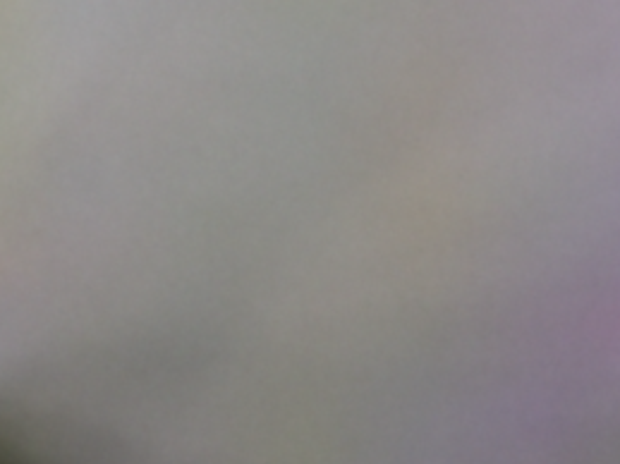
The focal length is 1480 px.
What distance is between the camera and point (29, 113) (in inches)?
5.08

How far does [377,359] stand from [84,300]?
0.03m

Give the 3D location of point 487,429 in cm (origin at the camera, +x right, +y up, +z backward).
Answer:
(1.5, -1.6, -12.2)

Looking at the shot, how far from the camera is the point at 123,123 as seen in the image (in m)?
0.13

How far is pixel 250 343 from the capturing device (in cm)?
12.6

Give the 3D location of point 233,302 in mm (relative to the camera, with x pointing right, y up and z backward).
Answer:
(-7, -6, -126)

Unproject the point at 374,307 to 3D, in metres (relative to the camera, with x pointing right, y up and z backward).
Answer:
(0.005, -0.006, -0.123)

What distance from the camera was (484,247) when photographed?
0.396 feet

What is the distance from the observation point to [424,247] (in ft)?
0.40

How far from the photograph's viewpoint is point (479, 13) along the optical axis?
11.9 centimetres

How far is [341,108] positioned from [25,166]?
0.03 meters

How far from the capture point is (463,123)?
120 mm

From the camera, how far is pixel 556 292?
4.71 inches

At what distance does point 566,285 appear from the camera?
0.391 feet

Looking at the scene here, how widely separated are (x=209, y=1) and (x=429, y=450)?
4.2 centimetres
